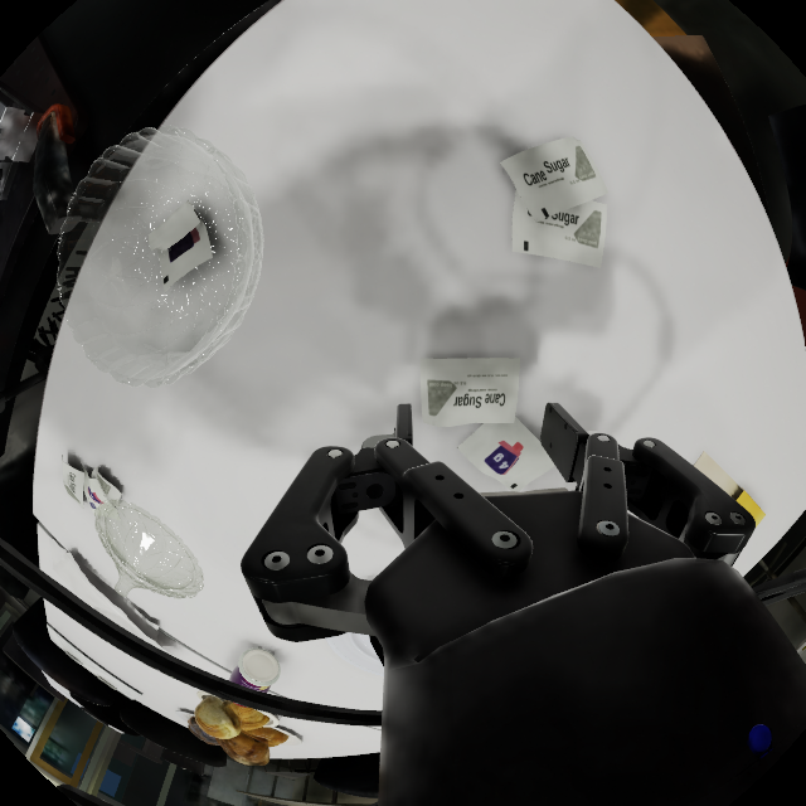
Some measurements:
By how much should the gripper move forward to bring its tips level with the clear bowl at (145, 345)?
0.6 centimetres

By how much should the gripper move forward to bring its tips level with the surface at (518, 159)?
2.6 centimetres

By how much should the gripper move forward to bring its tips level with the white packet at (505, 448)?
2.3 centimetres

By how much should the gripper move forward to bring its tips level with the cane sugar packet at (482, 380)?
2.7 centimetres

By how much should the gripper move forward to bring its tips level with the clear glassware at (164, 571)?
0.9 centimetres

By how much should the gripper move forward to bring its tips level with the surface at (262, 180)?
3.4 centimetres

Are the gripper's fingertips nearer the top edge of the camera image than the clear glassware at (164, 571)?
yes

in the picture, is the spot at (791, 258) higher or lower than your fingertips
higher

